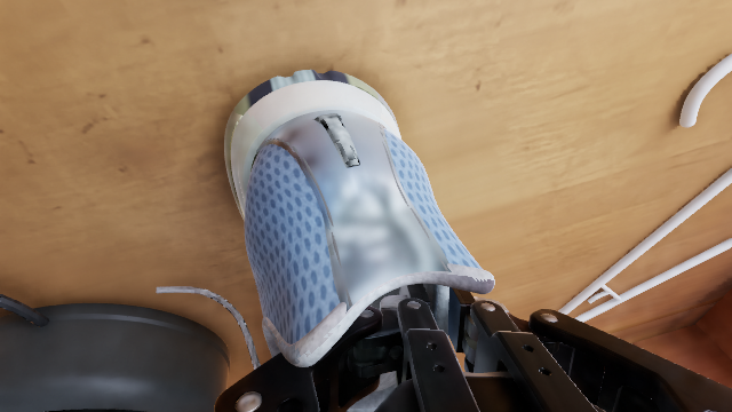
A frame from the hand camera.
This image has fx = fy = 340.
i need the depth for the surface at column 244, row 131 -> 0.131 metres.
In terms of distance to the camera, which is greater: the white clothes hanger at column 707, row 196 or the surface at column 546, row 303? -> The surface at column 546, row 303.
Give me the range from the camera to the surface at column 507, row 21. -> 0.147 metres.
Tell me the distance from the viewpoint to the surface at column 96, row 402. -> 0.181 metres.
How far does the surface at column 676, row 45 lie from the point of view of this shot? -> 0.172 metres.
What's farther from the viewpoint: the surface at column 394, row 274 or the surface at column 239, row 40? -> The surface at column 239, row 40.
